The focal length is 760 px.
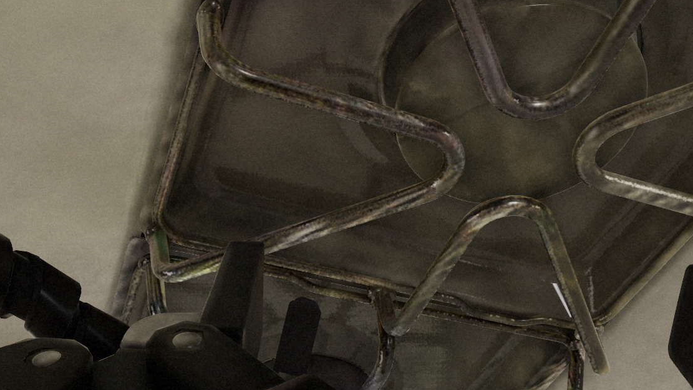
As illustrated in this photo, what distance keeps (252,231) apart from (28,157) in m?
0.095

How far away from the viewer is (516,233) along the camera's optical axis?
13.95 inches

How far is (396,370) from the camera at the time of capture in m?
0.423

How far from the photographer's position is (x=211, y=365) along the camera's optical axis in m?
0.104

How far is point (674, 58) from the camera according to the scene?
29.1 cm

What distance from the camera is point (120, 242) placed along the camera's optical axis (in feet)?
1.033

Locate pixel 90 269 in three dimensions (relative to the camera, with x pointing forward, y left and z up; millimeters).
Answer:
(325, 110, -32)

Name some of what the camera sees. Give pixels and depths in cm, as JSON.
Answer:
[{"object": "burner grate", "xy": [592, 347], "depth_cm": 32.1}]

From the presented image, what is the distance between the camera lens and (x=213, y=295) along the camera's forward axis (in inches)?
5.10

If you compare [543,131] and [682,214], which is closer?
[543,131]

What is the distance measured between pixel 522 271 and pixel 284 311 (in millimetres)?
119

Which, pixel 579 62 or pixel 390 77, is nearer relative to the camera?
pixel 579 62

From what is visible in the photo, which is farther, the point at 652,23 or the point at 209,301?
the point at 652,23

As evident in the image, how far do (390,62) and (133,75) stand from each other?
3.52 inches

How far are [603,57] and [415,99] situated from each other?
0.209 feet

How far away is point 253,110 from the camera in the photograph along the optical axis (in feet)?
0.981

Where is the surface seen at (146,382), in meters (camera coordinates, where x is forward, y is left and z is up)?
(0.109, 0.029, -0.027)

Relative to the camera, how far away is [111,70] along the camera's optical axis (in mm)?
257
